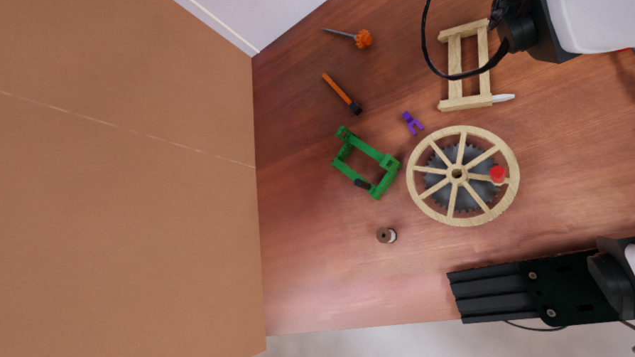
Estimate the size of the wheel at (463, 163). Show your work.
Actual span ≈ 15.1 cm
Edges: (463, 125), (463, 226)
Apparent span = 226 − 125 = 101 px
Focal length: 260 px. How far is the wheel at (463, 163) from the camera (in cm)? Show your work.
Distance = focal length × actual span ÷ apparent span = 260 × 15.1 ÷ 101 = 38.9 cm
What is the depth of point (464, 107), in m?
0.436
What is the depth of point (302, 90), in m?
0.680
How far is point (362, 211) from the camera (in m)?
0.493
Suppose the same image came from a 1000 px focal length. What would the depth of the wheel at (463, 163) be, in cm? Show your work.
Distance = focal length × actual span ÷ apparent span = 1000 × 15.1 ÷ 101 = 149.5 cm
